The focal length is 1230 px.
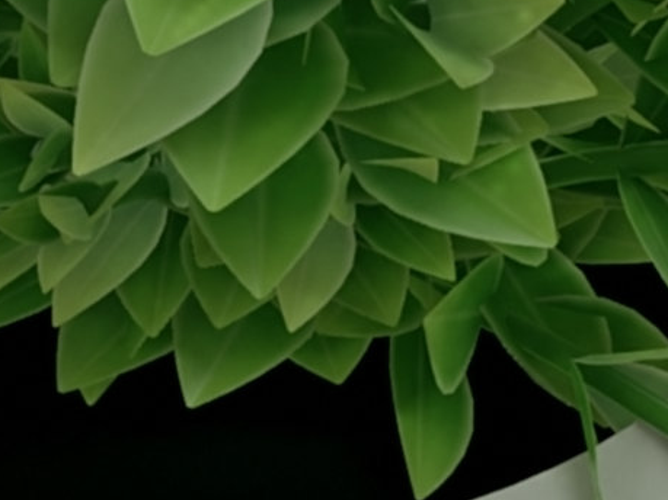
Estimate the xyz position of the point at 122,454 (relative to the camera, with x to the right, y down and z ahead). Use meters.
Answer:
(-0.015, 0.015, 0.090)

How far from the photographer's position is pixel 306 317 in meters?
0.073

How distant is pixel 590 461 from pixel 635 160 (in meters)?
0.018

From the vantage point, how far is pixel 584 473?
0.074m

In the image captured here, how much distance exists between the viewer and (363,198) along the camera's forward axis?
0.229 feet

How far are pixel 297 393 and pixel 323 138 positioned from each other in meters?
0.030

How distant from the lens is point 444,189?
0.066 meters

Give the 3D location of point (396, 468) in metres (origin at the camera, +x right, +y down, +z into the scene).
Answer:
(0.004, 0.015, 0.088)

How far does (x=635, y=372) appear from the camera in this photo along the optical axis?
0.262 ft

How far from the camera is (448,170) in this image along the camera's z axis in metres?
0.067

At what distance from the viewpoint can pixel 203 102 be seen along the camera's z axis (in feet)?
0.130

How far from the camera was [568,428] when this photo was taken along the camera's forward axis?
0.293ft

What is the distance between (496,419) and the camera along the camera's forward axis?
0.295 feet

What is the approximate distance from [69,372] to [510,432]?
3.1 centimetres

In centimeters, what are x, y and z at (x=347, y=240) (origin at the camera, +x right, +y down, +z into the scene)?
(0.1, -0.1, 7.9)
